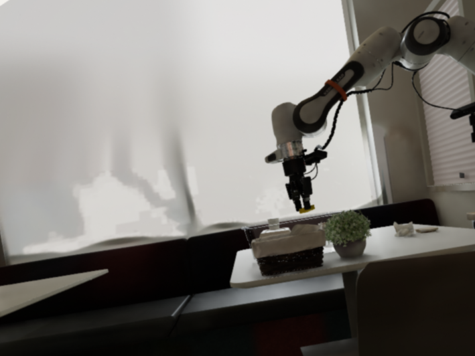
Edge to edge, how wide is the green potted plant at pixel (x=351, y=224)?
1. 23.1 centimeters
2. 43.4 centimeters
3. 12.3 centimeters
3.

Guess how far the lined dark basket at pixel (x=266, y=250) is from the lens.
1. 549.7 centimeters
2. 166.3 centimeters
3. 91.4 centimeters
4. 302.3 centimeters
3.

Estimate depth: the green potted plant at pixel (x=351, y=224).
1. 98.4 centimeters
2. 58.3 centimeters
1.

